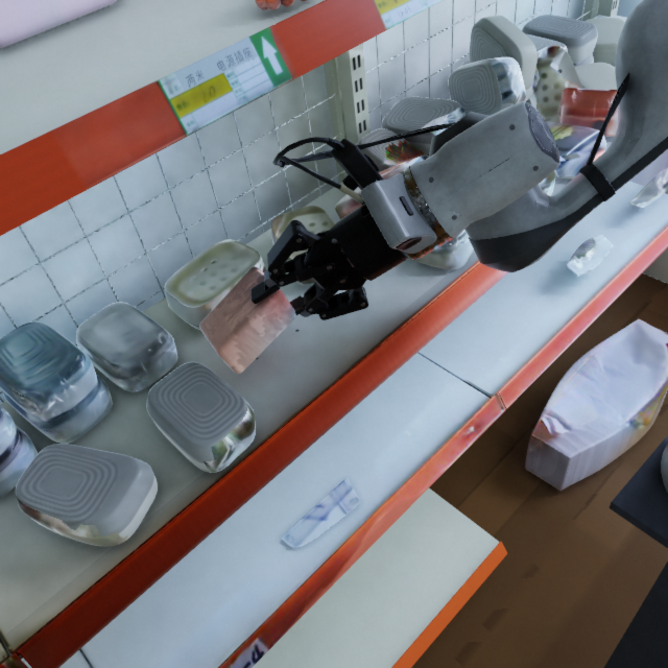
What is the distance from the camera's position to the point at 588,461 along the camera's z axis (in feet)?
5.310

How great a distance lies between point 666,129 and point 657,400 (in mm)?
1165

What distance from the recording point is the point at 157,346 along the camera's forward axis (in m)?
0.775

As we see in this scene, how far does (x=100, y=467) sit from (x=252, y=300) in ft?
0.781

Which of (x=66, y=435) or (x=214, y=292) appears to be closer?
(x=66, y=435)

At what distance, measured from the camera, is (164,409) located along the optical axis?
69.6cm

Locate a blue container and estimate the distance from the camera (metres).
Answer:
(28, 356), 0.723 metres

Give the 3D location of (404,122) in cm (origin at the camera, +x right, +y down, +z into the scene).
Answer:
(11.0, -33.0, 100.0)

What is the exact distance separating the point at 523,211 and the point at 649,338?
129.2cm

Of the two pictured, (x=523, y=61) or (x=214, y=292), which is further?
(x=523, y=61)

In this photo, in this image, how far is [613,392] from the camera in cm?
167.7

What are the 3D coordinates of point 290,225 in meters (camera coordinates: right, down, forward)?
(-0.046, -0.114, 0.679)

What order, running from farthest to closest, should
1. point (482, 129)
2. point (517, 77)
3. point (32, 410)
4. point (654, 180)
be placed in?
1. point (654, 180)
2. point (517, 77)
3. point (32, 410)
4. point (482, 129)

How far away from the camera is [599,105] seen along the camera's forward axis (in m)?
0.980

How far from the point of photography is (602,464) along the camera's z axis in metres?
1.681

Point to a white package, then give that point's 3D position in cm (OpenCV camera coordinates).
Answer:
(615,374), at (75.4, 10.8, 172.0)

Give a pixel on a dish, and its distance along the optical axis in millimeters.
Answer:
(195, 425), 677 millimeters

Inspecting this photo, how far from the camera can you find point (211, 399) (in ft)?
2.290

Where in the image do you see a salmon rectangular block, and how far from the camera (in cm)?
[243,341], 72.9 cm

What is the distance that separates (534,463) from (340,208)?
3.436 ft

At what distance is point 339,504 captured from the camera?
105.4 cm
